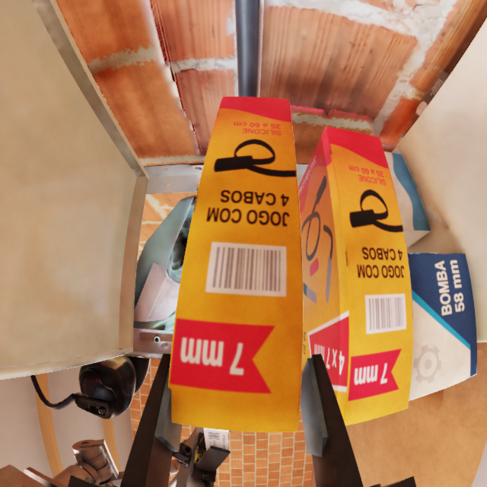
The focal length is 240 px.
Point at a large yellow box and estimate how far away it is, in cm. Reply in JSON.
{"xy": [238, 265], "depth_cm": 10.7}
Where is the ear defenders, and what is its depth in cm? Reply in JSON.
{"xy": [97, 383], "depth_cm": 24.0}
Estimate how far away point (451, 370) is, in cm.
13.4
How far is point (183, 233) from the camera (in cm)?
35.2
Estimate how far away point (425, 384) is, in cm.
13.1
